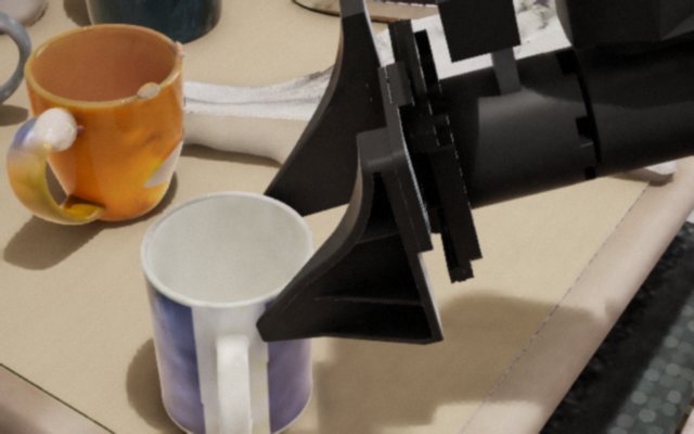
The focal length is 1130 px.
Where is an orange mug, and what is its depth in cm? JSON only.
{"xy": [92, 141], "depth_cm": 61.1}
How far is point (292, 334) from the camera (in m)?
0.49
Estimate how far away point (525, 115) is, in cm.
45.0
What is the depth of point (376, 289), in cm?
46.8
